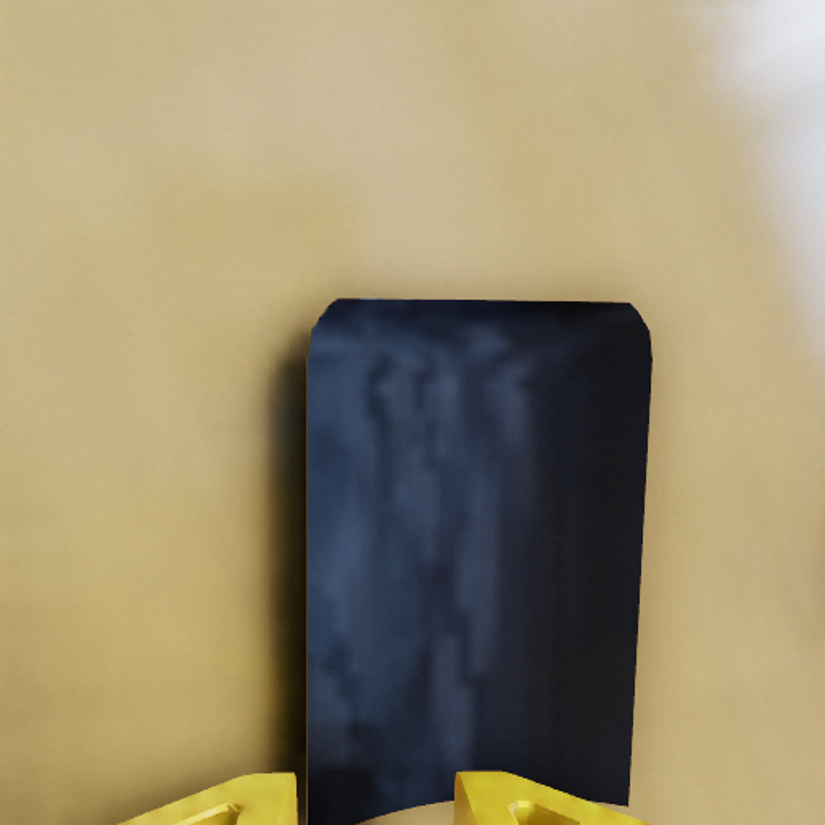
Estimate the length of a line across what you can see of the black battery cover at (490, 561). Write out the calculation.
True size ≈ 3.7 cm
Edges: (306, 561), (640, 561)
Size in pixels = 640 - 306 = 334 px
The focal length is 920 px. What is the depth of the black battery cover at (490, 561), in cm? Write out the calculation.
Distance from the camera = focal length × true size / size in pixels = 920 × 3.7 / 334 = 10.2 cm
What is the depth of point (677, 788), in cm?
11.3
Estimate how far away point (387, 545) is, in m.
0.097
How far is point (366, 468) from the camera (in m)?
0.095
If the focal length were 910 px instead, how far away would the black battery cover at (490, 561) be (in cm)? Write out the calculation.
Distance from the camera = focal length × true size / size in pixels = 910 × 3.7 / 334 = 10.1 cm
